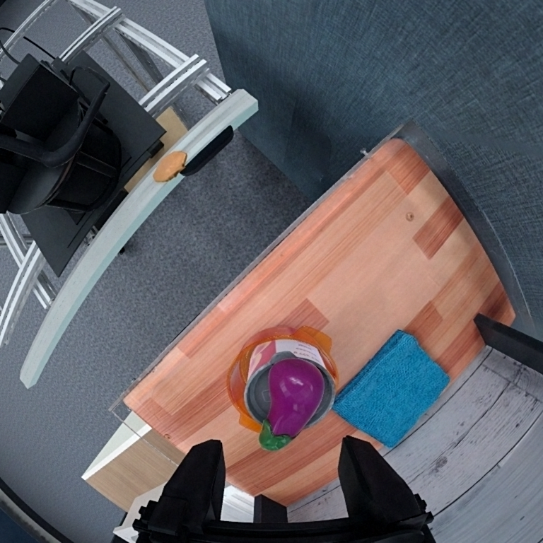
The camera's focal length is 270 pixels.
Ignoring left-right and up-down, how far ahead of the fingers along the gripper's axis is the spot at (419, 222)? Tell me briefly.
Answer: Estimated 0.135 m.
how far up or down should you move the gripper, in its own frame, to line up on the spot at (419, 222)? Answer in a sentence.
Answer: The gripper's vertical error to the spot at (419, 222), expressed in its own frame, is 0.115 m up.
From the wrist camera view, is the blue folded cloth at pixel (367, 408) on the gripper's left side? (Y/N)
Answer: N
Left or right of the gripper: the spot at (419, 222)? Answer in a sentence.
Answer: The answer is right.
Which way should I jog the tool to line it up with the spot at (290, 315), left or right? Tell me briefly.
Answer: Right, I think.
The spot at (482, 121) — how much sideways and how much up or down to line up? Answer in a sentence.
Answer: Translate 0.159 m to the right and 0.193 m up.
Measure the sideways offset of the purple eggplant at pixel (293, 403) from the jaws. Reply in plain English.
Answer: For the purple eggplant at pixel (293, 403): 0.008 m to the right.
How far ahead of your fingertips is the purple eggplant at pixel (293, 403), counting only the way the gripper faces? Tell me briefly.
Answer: About 0.051 m.
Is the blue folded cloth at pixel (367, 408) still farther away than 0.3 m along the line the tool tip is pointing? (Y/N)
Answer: N
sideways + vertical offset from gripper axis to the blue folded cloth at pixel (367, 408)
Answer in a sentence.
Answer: In the tool frame, pointing the fingers straight at the blue folded cloth at pixel (367, 408) calls for a shift of 0.090 m to the right and 0.066 m down.
